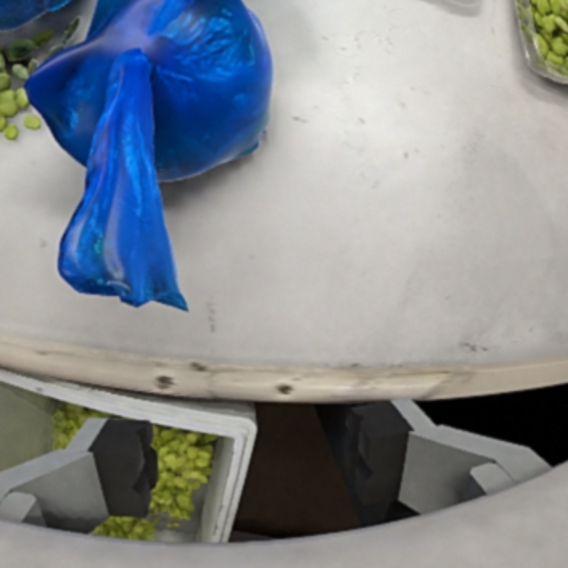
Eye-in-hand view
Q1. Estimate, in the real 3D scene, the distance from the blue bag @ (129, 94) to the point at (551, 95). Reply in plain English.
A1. The distance from the blue bag @ (129, 94) to the point at (551, 95) is 0.449 metres.

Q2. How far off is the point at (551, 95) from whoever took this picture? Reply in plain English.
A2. Judging by eye, the point at (551, 95) is 0.350 metres from the camera.

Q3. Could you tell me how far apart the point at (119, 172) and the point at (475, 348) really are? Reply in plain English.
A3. The straight-line distance between the point at (119, 172) and the point at (475, 348) is 0.374 metres.

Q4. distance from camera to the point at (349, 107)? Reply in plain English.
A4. The range from the camera to the point at (349, 107) is 0.326 metres.

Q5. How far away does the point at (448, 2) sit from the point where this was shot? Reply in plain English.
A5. Along the camera's viewing axis, the point at (448, 2) is 0.319 metres out.

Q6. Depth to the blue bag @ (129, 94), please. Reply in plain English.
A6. In this image, the depth of the blue bag @ (129, 94) is roughly 0.178 metres.

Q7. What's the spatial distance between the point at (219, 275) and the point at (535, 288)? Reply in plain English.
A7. The distance of the point at (219, 275) from the point at (535, 288) is about 0.342 metres.

